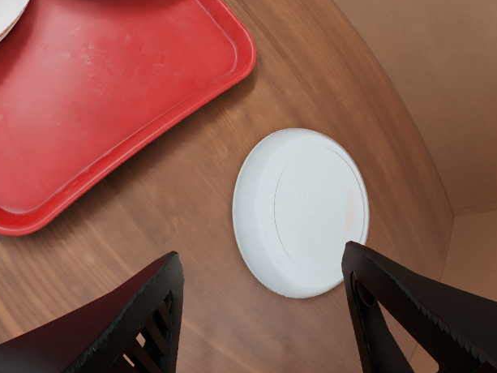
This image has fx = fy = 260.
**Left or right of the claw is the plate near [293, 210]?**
right

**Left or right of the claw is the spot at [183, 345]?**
left

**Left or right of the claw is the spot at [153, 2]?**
left

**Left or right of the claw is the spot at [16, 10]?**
left

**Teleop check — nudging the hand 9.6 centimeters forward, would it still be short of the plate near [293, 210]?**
yes

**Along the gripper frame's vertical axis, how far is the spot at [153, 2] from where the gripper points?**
up 13.8 centimeters

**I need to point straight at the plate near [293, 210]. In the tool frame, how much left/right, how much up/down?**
right 3.5 centimeters, down 5.9 centimeters

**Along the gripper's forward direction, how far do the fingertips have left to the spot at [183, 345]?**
3.0 centimeters

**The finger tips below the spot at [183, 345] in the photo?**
no

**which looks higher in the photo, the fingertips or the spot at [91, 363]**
the fingertips

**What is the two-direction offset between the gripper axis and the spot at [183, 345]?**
left 5.9 centimeters, down 13.6 centimeters

